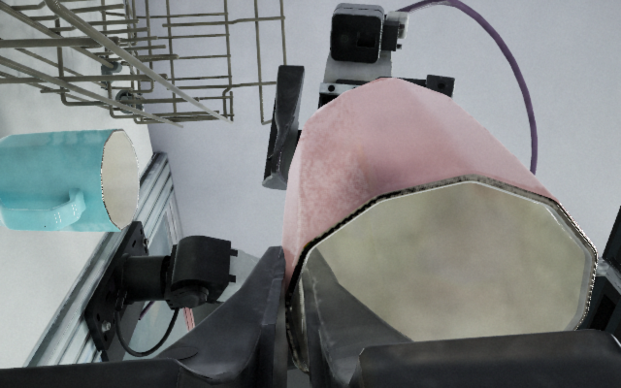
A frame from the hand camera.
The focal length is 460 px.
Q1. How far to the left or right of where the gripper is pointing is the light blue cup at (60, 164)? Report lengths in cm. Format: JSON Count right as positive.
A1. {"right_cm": -16.8}

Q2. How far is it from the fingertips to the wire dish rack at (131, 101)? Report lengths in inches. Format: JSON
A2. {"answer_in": 13.6}

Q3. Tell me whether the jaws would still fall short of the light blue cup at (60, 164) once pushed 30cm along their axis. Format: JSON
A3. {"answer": false}

